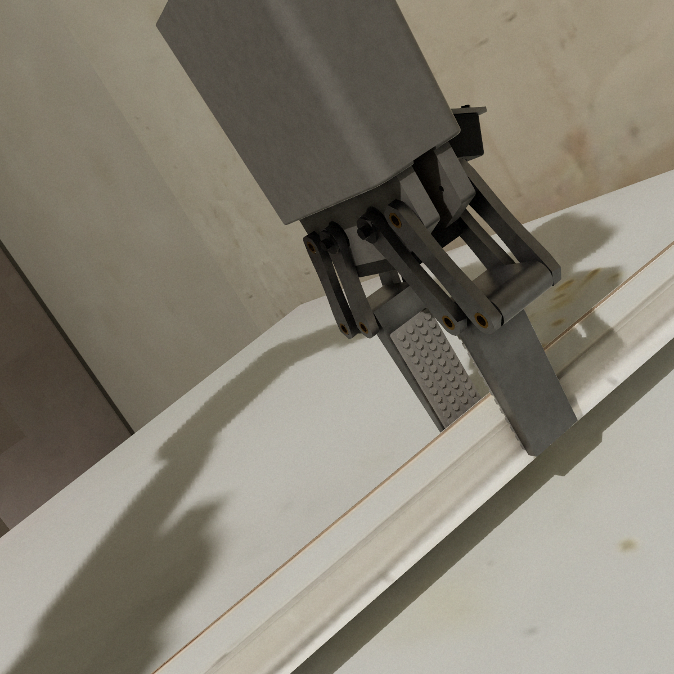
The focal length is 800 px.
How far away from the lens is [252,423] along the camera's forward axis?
0.640m

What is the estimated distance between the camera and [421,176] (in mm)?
279

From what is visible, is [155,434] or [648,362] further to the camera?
[155,434]

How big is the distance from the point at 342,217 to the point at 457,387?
0.310 feet

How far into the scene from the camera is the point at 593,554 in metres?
0.263

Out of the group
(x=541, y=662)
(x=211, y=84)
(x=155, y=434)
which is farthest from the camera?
(x=155, y=434)

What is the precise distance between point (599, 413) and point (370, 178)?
0.522ft

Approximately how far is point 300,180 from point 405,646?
170mm

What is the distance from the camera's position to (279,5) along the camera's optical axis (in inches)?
9.53

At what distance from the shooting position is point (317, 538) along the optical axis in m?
0.299

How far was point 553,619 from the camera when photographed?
0.245 m

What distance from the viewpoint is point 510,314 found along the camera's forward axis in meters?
0.259

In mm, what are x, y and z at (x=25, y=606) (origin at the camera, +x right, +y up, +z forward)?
(-211, -183, 539)

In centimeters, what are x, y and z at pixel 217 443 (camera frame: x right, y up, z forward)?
(-9.7, -8.6, 64.6)

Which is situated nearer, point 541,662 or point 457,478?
point 541,662

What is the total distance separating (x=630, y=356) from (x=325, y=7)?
0.591ft

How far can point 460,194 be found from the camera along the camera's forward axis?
269 millimetres

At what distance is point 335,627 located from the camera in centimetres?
27.1

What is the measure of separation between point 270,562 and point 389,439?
102 mm

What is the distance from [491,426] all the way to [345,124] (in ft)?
0.411

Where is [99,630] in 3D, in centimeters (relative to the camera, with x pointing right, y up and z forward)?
(-12.9, -15.9, 43.2)

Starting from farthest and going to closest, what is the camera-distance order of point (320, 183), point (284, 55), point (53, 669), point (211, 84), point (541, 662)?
point (53, 669)
point (211, 84)
point (320, 183)
point (284, 55)
point (541, 662)

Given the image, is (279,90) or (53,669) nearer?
(279,90)
